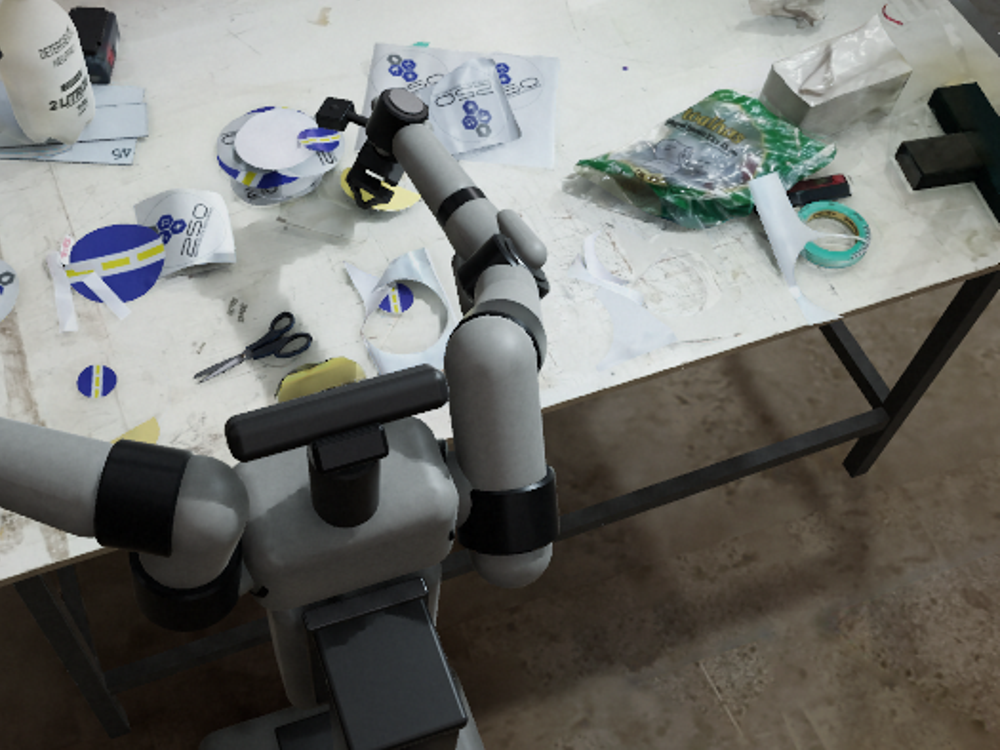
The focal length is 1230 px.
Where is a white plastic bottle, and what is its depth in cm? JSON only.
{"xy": [48, 73], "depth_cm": 167.3}
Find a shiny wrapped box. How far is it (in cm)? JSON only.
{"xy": [810, 103], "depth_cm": 177.8}
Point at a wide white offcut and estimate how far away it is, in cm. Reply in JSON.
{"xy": [635, 339], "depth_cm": 164.0}
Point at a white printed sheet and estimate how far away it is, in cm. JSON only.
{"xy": [191, 225], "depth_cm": 171.4}
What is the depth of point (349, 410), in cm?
96.1
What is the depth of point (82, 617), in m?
2.165
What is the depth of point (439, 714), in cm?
109.4
